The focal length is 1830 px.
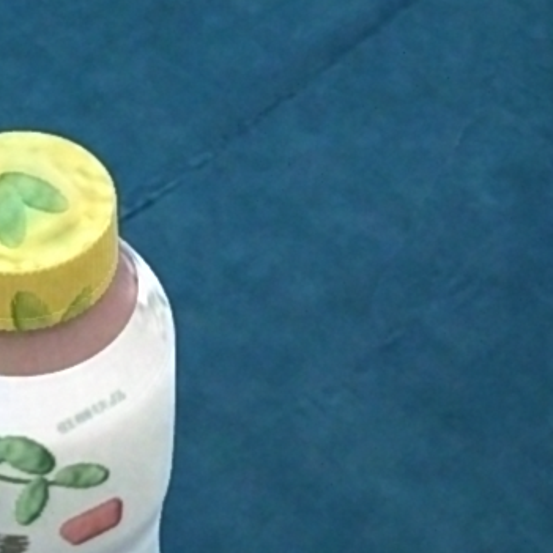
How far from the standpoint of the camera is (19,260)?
34.9cm

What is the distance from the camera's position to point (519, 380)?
1.991 feet

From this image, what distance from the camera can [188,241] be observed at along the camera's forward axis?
2.101 ft

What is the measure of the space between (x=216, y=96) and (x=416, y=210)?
92mm

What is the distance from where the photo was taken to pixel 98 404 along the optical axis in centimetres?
37.2

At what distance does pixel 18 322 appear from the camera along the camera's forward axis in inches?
14.10

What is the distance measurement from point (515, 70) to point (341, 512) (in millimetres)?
219

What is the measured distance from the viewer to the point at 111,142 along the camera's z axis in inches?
26.43

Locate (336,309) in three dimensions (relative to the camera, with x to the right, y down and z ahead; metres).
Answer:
(0.020, 0.011, 0.623)

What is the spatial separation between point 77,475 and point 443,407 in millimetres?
237

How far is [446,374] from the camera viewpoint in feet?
1.992

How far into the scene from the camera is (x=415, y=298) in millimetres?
628

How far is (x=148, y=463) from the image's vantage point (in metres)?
0.399

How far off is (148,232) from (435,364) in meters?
0.112

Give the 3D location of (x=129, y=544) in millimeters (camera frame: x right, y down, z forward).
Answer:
(-33, 60, 415)

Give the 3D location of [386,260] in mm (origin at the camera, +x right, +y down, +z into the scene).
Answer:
(38, -6, 639)
